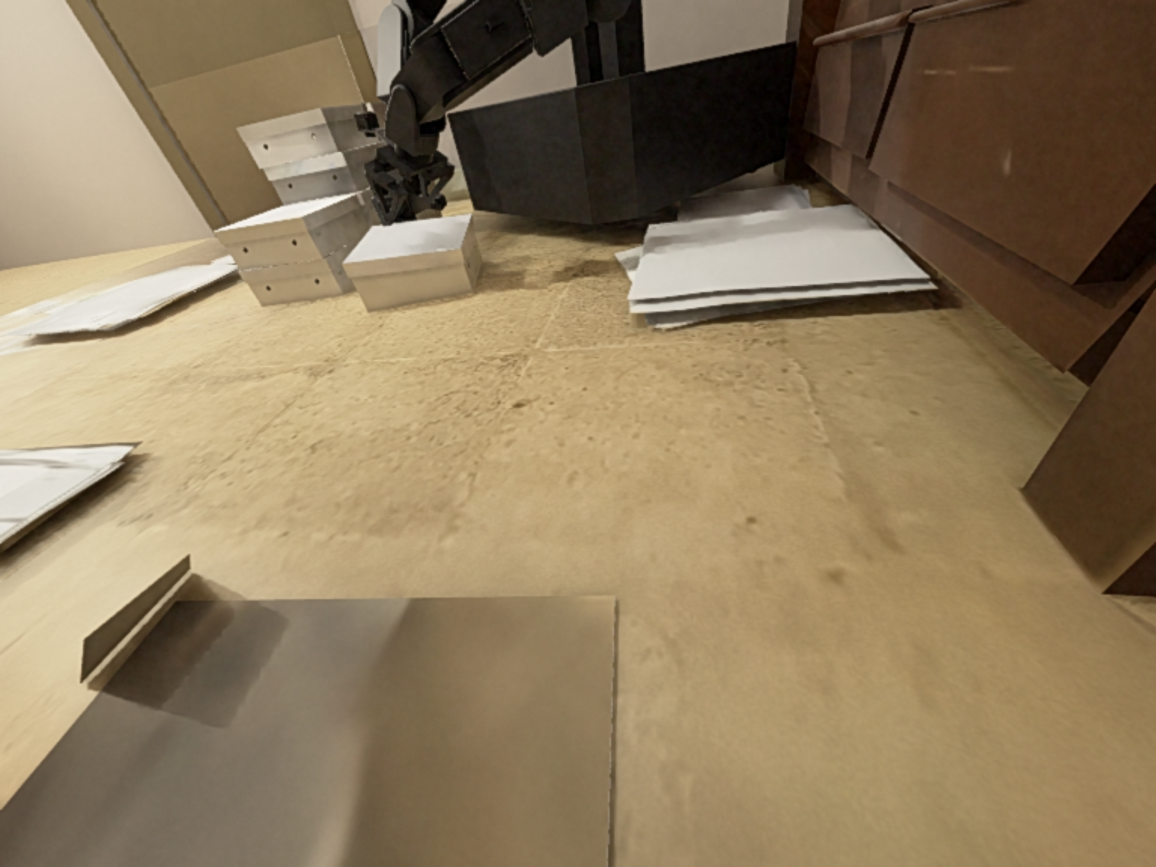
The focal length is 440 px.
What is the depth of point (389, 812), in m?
0.206
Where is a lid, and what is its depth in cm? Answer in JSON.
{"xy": [298, 268], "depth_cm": 86.5}
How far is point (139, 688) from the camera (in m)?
0.277
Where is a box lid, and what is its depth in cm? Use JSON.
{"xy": [420, 247], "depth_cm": 75.2}
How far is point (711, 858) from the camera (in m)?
0.179
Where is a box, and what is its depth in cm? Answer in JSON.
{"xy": [300, 243], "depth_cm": 83.2}
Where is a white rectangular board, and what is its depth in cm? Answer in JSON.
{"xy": [827, 249], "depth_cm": 57.6}
